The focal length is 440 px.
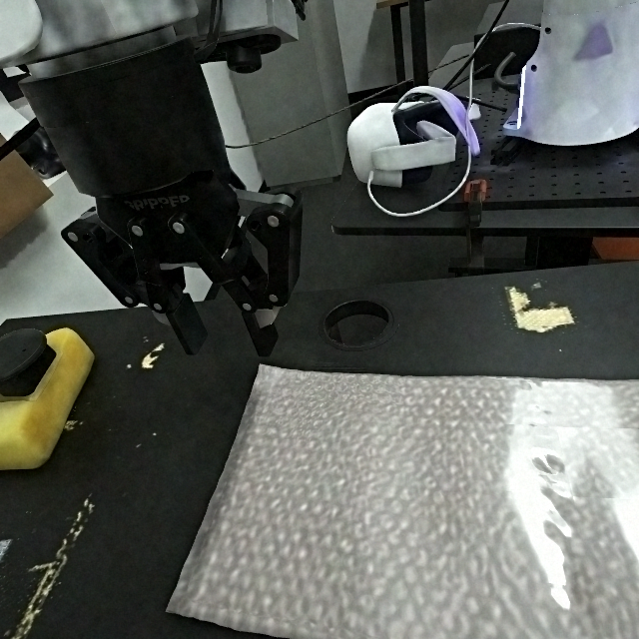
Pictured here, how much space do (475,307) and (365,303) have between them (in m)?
0.118

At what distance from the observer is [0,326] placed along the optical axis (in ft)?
2.070

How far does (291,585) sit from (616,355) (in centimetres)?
31.8

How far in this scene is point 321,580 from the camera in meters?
0.284

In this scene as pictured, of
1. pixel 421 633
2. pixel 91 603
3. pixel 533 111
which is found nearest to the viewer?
pixel 421 633

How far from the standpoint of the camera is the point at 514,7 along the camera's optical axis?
3.499ft

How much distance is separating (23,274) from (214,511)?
0.927 metres

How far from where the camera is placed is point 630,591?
245 millimetres

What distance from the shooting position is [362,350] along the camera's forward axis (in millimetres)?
443

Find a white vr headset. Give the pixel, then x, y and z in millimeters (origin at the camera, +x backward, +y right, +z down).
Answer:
(389, 141), at (-622, 99, -250)

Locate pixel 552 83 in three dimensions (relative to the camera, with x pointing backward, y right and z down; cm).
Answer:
(-54.8, 28.8, -29.2)

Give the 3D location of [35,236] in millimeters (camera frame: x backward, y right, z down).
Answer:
(-1044, -670, -197)

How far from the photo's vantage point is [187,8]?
6.90 inches

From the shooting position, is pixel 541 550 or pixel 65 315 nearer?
pixel 541 550

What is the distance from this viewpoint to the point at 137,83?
172 mm

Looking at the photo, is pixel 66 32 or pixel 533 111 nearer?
pixel 66 32

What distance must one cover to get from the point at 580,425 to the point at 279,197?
0.911 feet

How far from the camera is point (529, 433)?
0.332 meters
